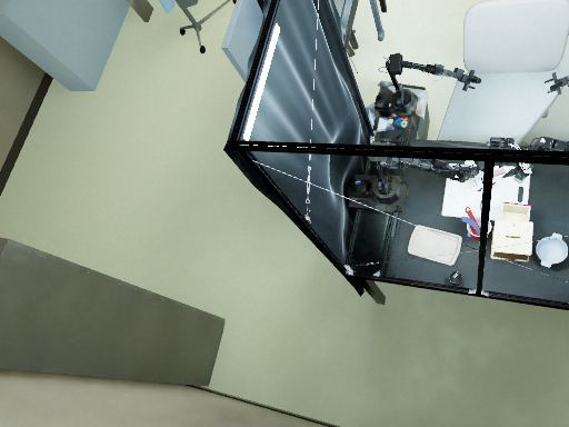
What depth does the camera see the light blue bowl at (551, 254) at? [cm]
approximately 200 cm
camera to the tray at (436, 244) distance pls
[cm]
approximately 219 cm
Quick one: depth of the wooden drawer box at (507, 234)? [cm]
approximately 199 cm
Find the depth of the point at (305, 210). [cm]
approximately 172 cm
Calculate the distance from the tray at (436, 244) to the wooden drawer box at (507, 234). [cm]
approximately 32 cm
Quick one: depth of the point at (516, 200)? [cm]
approximately 213 cm
